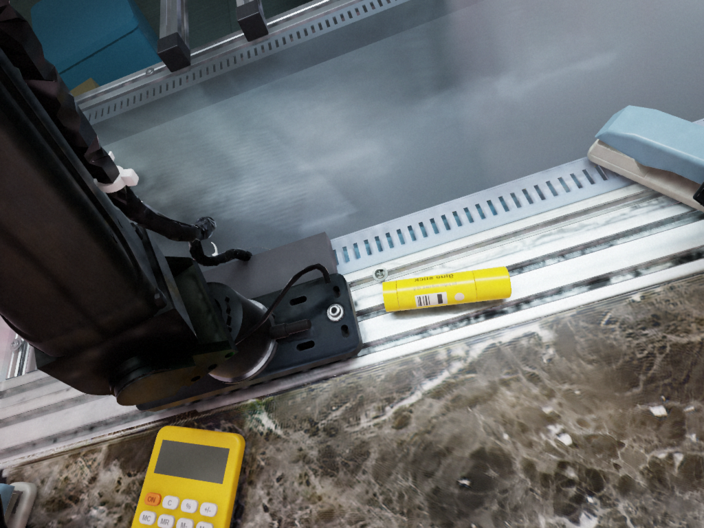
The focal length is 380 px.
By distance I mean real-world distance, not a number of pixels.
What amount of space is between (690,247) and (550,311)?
0.119 metres

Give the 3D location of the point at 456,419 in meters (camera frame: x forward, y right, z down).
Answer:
(0.284, 0.079, 0.118)

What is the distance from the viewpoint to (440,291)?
0.988ft

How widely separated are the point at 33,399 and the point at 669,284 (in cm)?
58.6

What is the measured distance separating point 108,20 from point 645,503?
2102 mm

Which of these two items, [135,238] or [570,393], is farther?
[570,393]

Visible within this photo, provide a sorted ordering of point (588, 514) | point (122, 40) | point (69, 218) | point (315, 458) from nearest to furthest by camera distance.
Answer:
point (69, 218), point (588, 514), point (315, 458), point (122, 40)

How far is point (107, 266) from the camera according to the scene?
0.162 meters

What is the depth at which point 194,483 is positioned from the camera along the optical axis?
29.7 cm

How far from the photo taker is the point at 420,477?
0.274 metres

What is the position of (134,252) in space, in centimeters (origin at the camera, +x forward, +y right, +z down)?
(18.0, -10.4, -0.5)

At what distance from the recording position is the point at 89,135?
0.459 ft

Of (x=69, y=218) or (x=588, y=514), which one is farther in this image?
(x=588, y=514)

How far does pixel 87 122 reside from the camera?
0.138 metres

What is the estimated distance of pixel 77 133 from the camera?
5.33 inches

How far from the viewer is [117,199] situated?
0.541 ft

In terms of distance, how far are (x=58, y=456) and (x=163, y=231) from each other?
12.15 inches
